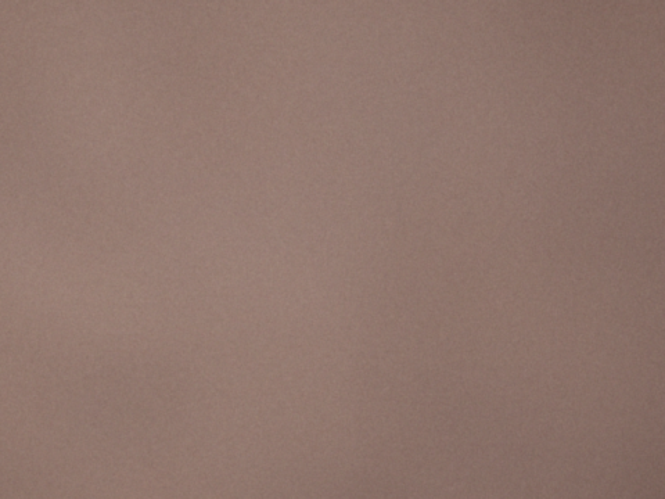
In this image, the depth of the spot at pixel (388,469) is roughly 56.8 centimetres.
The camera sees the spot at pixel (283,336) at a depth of 53.7 centimetres.
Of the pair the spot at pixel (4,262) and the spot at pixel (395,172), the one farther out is the spot at pixel (4,262).
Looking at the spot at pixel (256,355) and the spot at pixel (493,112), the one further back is the spot at pixel (256,355).
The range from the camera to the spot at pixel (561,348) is 48.9 centimetres.
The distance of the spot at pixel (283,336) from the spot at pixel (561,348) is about 17.0 centimetres.
